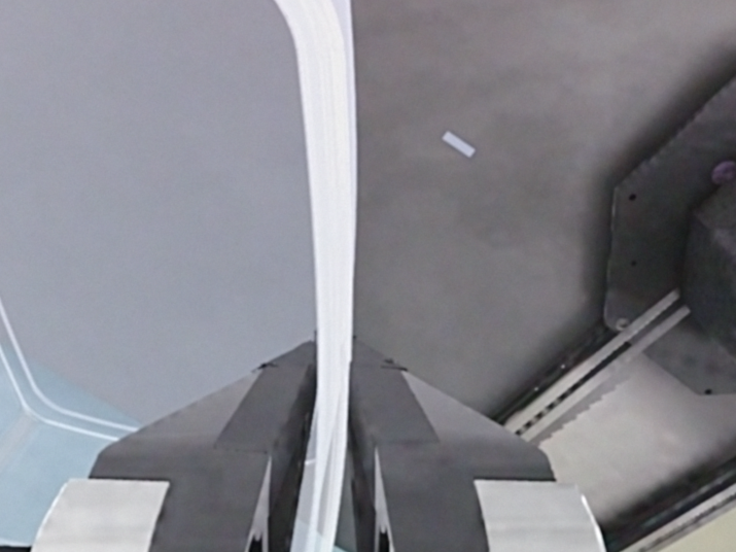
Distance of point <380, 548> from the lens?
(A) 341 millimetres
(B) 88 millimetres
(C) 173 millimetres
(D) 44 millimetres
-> B
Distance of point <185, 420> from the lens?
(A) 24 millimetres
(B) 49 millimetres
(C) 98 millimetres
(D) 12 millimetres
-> C
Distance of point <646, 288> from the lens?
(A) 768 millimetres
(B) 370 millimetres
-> B
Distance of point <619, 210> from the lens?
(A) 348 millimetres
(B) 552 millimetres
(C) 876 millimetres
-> A
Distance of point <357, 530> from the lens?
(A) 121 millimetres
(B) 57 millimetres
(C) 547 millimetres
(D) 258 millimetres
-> A
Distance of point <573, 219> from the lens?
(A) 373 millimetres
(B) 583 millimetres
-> A
